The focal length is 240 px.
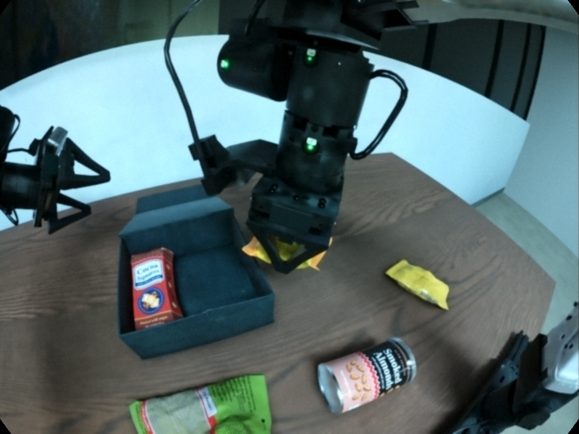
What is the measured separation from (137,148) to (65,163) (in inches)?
14.96

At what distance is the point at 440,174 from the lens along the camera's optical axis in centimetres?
130.9

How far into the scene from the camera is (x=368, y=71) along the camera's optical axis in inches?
5.26

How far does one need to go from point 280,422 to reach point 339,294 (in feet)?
0.719

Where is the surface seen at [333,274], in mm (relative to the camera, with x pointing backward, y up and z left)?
(-407, -99, -76)

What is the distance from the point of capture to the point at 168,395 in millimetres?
219

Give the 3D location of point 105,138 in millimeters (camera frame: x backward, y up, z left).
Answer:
(-464, 197, 460)

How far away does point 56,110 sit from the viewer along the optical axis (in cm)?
35.1

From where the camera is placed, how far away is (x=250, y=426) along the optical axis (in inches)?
7.21

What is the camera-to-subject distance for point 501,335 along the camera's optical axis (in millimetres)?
291

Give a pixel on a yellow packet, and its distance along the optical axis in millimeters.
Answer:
[418, 278], 380 millimeters

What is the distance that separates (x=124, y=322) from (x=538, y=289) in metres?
0.854

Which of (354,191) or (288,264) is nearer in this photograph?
(288,264)

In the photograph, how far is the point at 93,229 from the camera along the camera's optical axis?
430 millimetres

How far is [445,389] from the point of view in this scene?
235 millimetres

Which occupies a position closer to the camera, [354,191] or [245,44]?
[245,44]

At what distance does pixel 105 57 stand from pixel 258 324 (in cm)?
63.3

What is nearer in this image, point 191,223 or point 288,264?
point 288,264
